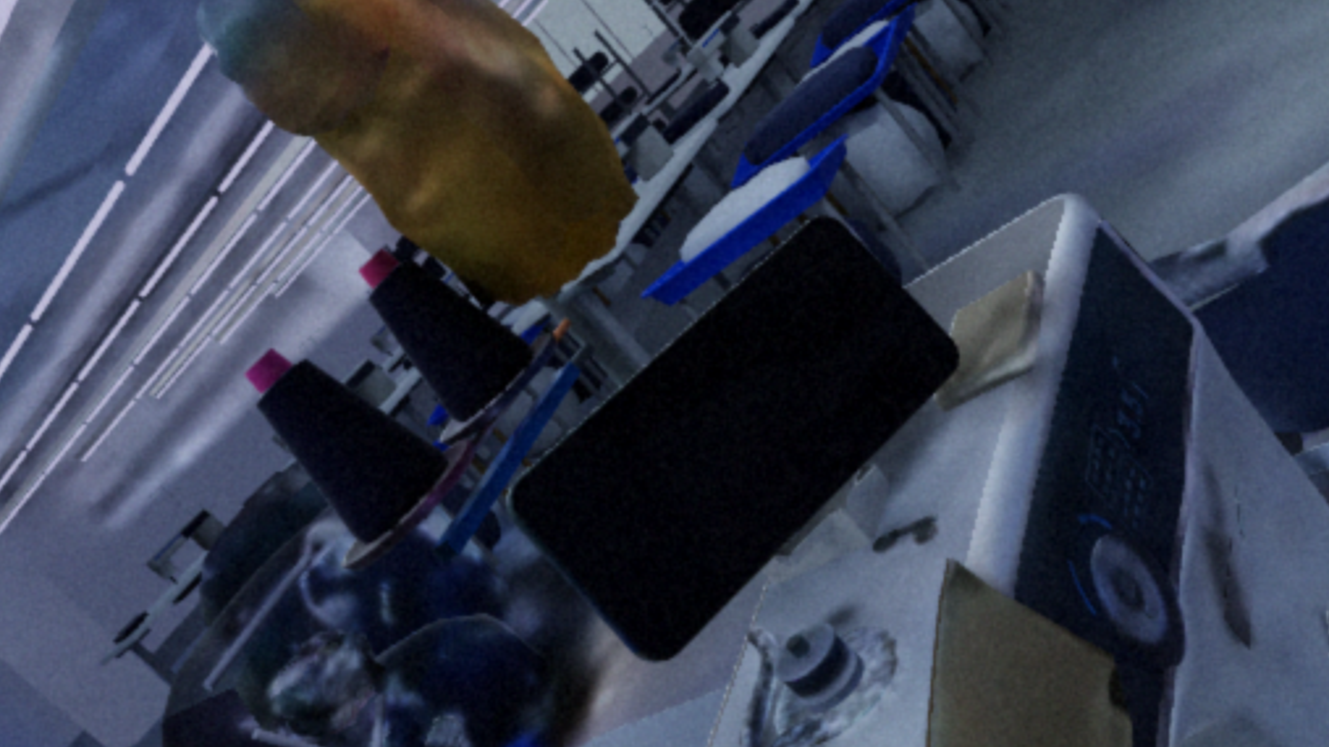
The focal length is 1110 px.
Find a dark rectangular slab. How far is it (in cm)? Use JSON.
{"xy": [656, 570], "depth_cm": 35.2}
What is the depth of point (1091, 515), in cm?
35.6
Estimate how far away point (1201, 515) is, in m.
0.40
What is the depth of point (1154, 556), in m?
0.36
